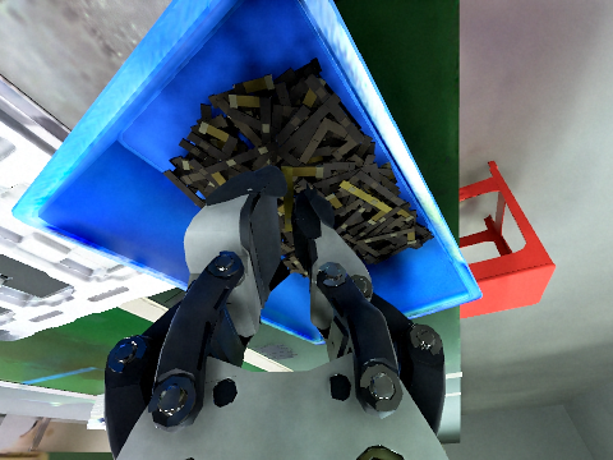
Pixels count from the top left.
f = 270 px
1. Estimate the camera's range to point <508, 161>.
105.4 centimetres.
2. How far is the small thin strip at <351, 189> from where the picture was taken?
15.2 centimetres.
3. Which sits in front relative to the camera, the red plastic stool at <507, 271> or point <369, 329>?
Point <369, 329>.
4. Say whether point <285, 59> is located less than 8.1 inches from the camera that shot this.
Yes.
